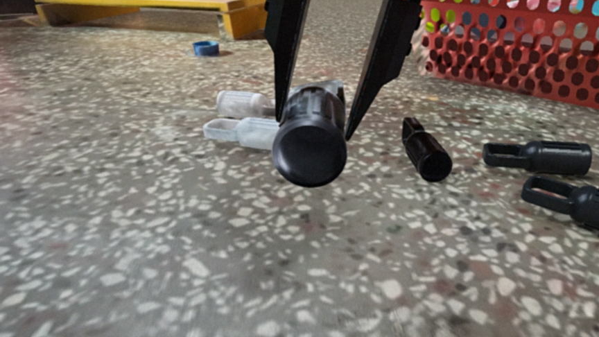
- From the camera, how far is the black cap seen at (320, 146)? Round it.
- About 7in
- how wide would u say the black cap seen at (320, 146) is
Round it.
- About 1in
